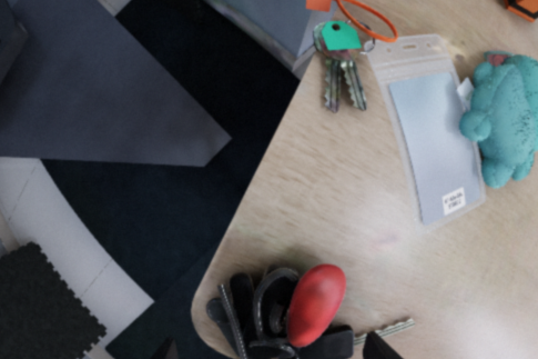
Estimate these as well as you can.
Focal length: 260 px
The separation between the fingertips and the id badge @ (x=415, y=119) measures 14 centimeters.
Measured at the fingertips, my distance to the teal plush keychain @ (x=515, y=121) is 17 centimeters.
Distance from the claw tips to pixel (x=105, y=40) is estimated at 22 centimeters.
